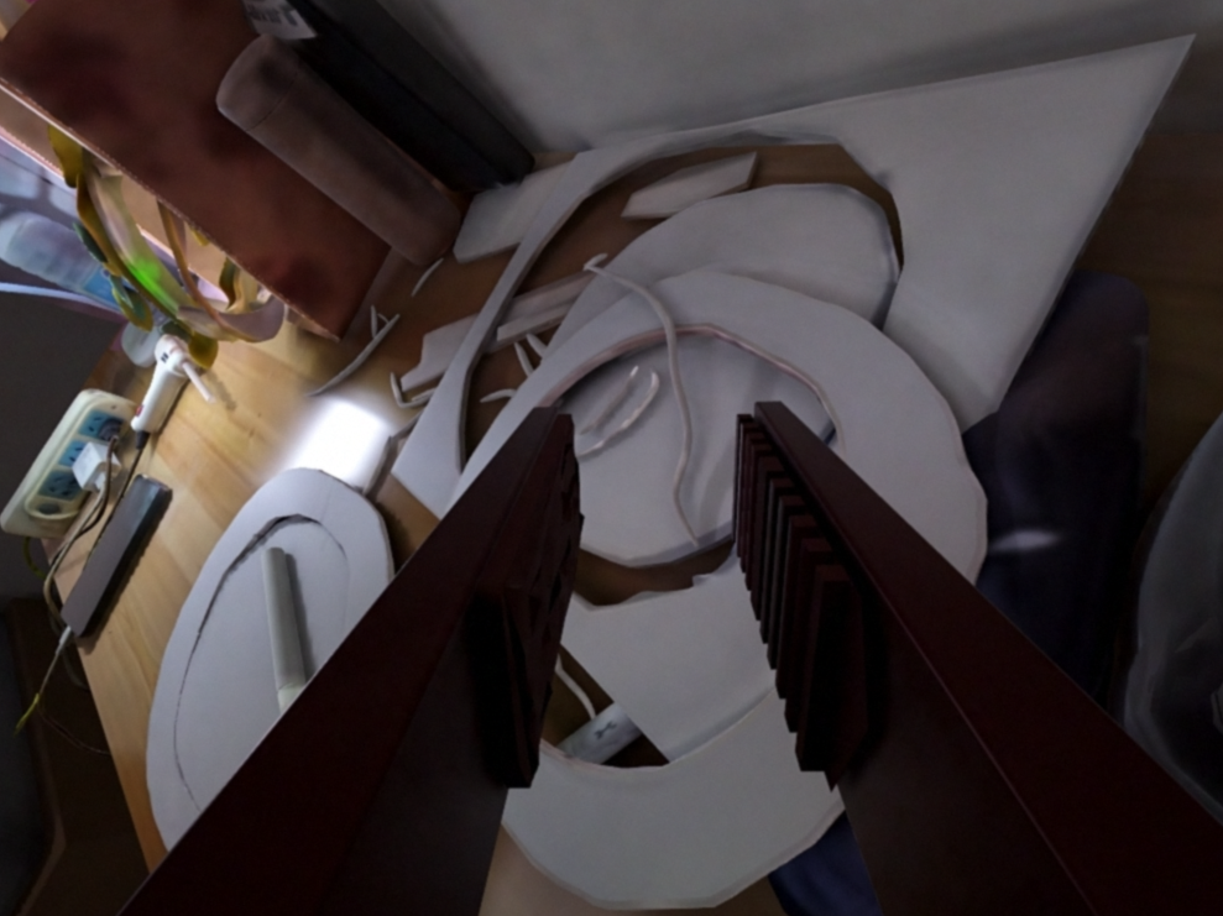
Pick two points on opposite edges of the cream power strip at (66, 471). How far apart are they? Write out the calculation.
True size ≈ 19.5 cm
Edge pixels: (26, 536), (115, 395)
Size in pixels = sqrt((115 - 26)^2 + (536 - 395)^2) = 167 px
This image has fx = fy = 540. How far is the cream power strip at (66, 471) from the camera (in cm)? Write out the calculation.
Depth = focal length * true size / size in pixels = 540 * 19.5 / 167 = 63.1 cm
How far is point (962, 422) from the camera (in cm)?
17.5
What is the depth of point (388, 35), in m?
0.34
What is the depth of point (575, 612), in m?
0.25
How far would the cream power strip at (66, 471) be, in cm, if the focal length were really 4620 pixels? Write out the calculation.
Depth = focal length * true size / size in pixels = 4620 * 19.5 / 167 = 539.5 cm
